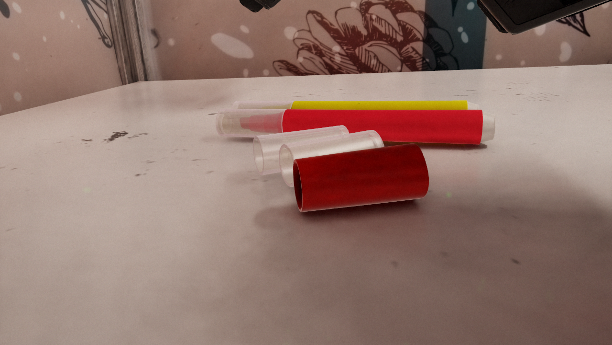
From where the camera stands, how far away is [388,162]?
0.120 m

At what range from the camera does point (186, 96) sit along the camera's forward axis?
39.4cm

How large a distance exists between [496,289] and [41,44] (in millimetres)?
523

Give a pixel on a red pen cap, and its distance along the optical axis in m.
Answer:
(336, 173), 0.117 m

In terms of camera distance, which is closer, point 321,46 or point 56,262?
point 56,262

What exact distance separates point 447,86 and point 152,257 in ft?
1.117

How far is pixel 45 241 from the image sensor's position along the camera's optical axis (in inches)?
4.50

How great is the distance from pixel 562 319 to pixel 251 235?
0.073 metres

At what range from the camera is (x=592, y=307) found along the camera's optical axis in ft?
0.256

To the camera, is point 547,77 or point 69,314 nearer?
point 69,314

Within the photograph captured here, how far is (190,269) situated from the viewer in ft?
0.320

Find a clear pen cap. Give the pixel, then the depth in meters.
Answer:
(264, 119), 0.207 meters

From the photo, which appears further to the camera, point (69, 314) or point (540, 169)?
point (540, 169)

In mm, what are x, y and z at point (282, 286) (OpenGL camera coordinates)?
(-5, -24, -89)

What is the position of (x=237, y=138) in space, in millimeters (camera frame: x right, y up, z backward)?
(-36, 18, -221)

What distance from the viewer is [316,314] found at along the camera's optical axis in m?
0.080

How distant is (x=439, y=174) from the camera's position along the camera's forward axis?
0.153 m

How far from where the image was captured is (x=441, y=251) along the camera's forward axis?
0.100 meters

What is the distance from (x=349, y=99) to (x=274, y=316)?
0.271 m
